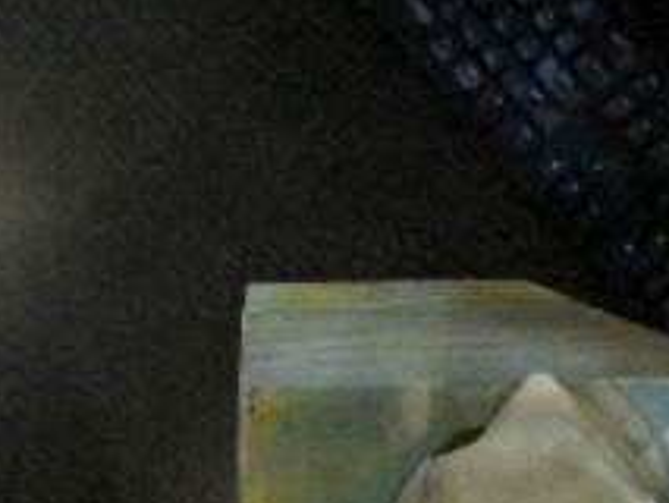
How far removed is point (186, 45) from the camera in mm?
426

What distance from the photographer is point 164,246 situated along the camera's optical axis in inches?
17.22

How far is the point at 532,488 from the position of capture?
5.35 inches

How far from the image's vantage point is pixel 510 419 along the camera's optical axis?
0.132m

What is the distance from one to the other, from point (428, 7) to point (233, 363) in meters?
0.261

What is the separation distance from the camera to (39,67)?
1.358 feet

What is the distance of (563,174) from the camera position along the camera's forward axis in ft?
1.461

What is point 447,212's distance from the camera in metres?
0.461

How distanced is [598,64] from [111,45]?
30.6 centimetres

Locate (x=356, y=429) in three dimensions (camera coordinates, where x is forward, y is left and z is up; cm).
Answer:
(14.0, -0.4, -3.5)

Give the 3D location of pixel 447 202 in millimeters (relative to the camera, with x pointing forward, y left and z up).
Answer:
(461, -74, 34)

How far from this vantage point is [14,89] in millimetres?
413

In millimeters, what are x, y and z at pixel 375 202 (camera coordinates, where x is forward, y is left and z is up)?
(454, -25, 34)

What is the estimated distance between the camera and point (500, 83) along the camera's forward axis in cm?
42.6
